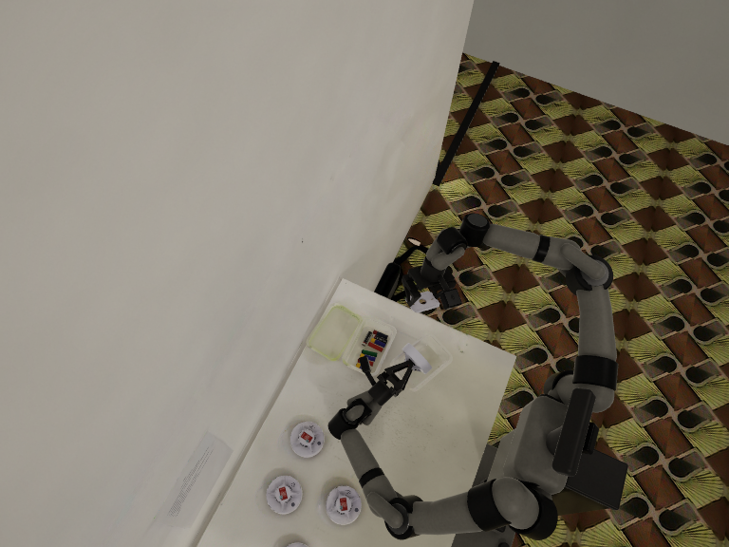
Is the white smoke detector at [347, 499] in front of the spot at pixel [395, 330], as seen from the camera?
(A) Yes
(B) No
A
quick q: the spot at pixel [570, 283] under 9 feet from the cam?
(A) Yes
(B) No
A
How far are the spot at pixel [494, 242] and the spot at pixel [277, 491] from each other?
(A) 5 feet
(B) 11 feet
(C) 3 feet
C
What's the difference between how far the spot at pixel [277, 491] is and how far the spot at pixel [460, 527] is from the camera?
(A) 4 feet
(B) 8 feet
(C) 2 feet
(D) 1 foot
D
How far from the camera would you say the spot at pixel [494, 242] is?
(A) 7 feet
(B) 2 feet
(C) 4 feet
(D) 3 feet
C
What's the range from the camera to the spot at pixel [347, 415]?
(A) 8 feet
(B) 5 feet
B
